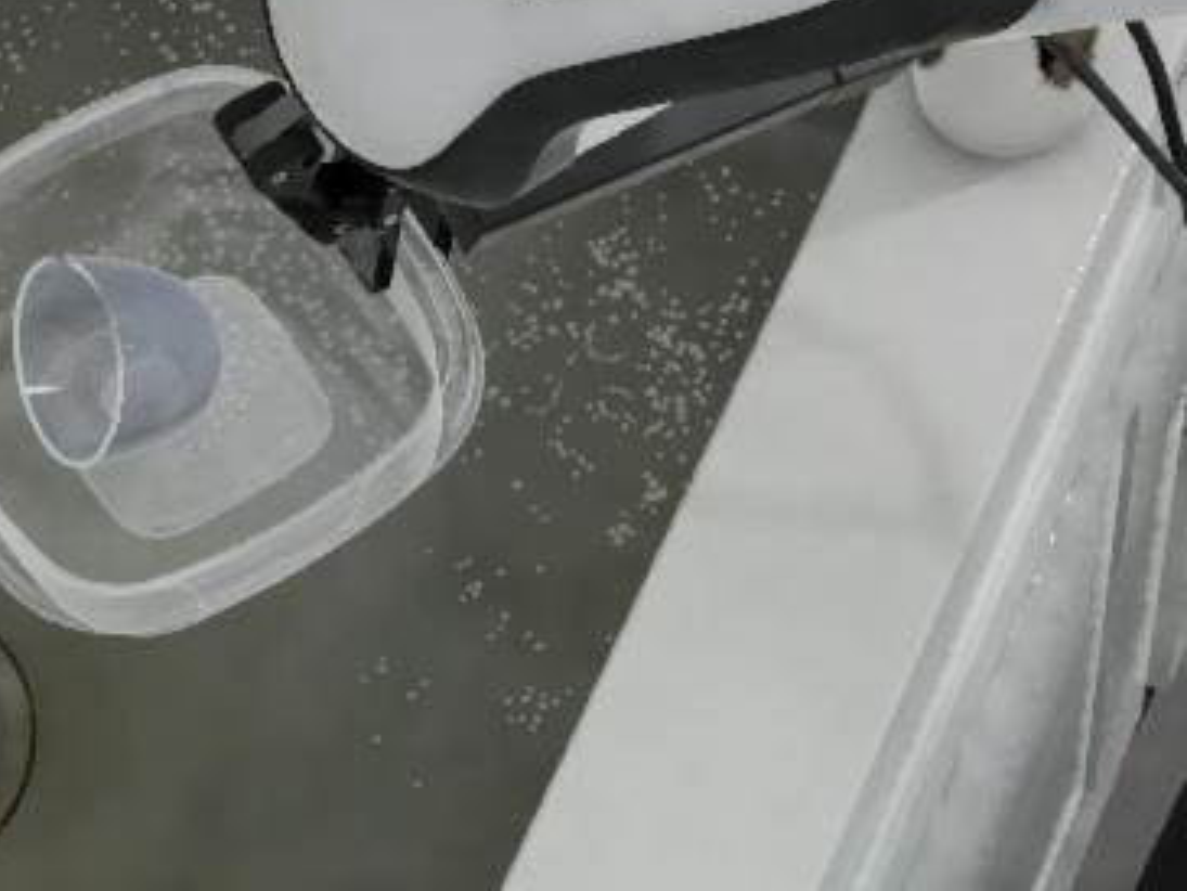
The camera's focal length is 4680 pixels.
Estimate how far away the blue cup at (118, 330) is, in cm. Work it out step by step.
Real size ≈ 5.9 cm
Endpoints: (118, 260), (118, 458)
Size in pixels = 458 - 260 = 198 px
Depth = focal length · real size / size in pixels = 4680 · 5.9 / 198 = 139.5 cm
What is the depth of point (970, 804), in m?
1.724
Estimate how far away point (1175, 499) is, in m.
2.029
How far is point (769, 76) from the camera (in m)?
1.009
